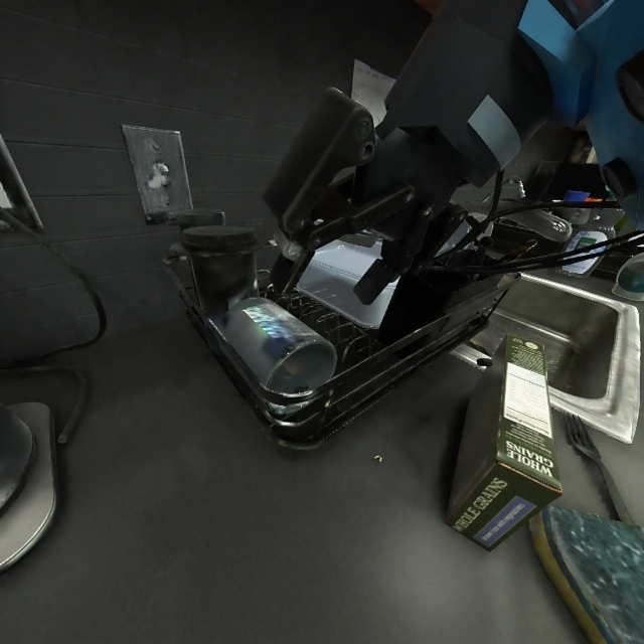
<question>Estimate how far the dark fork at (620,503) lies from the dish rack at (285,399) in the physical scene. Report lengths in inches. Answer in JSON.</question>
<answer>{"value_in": 12.3}</answer>
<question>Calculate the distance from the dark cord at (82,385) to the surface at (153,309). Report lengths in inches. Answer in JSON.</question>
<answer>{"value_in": 5.8}</answer>
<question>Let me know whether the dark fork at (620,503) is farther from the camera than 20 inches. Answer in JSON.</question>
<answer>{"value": false}</answer>
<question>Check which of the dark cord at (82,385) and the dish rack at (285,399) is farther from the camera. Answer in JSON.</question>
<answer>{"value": "dark cord"}</answer>
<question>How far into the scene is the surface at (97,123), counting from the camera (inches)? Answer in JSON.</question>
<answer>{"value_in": 11.3}</answer>
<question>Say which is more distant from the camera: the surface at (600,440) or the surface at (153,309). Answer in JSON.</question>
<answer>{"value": "surface at (153,309)"}</answer>
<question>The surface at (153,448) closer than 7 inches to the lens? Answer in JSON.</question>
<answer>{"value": false}</answer>
